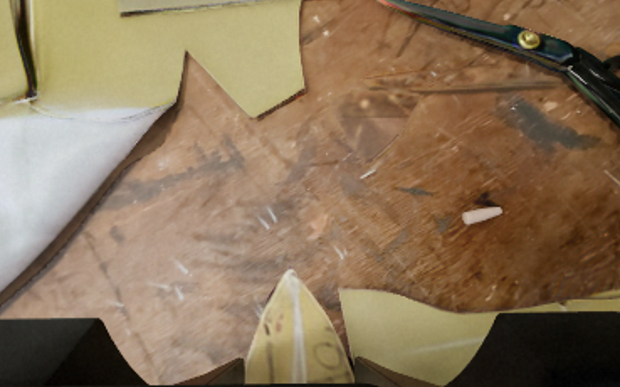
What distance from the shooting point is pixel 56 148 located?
0.212 metres

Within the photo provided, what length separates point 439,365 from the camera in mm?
211

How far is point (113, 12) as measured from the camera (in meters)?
0.270

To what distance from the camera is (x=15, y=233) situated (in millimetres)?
202

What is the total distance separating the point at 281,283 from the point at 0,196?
192 mm

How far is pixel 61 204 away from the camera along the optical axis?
0.703 ft

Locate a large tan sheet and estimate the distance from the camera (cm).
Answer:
[59,34], 25.8 cm

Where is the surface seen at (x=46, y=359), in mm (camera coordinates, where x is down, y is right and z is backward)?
(20, -33, -39)

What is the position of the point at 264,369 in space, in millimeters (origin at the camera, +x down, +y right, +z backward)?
(78, -22, -147)

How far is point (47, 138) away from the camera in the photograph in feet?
0.699

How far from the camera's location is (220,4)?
0.272 m

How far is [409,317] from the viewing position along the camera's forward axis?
0.218 metres
